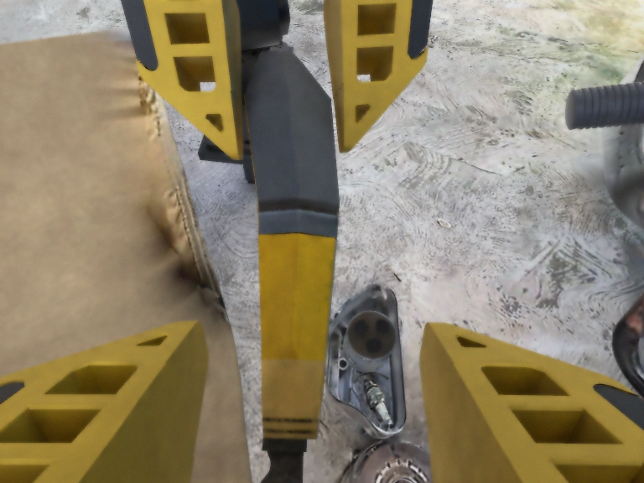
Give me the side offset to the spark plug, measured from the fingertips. Right: 5.9 cm.
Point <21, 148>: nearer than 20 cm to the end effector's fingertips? Nope.
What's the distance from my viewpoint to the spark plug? Approximately 45.6 cm.
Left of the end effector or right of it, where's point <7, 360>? Left.
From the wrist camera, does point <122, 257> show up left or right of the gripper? Left.
